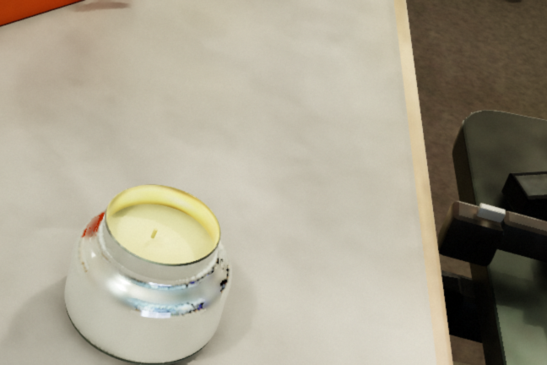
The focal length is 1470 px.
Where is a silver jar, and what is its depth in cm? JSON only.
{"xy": [138, 258], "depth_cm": 70.1}
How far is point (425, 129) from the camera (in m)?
2.264
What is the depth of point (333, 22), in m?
1.014
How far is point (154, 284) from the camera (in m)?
0.709
